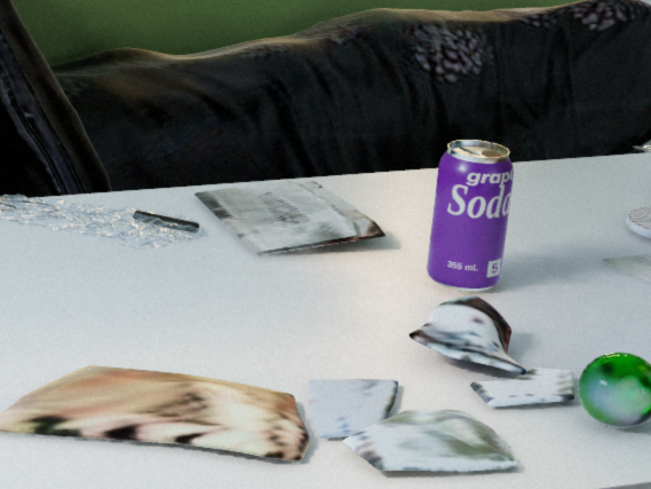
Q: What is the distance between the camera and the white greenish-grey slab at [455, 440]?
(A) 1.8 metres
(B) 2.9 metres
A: (B)
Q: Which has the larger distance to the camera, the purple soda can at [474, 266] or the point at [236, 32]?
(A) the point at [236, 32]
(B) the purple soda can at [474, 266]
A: (A)
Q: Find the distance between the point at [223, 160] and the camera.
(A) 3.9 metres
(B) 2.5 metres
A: (A)
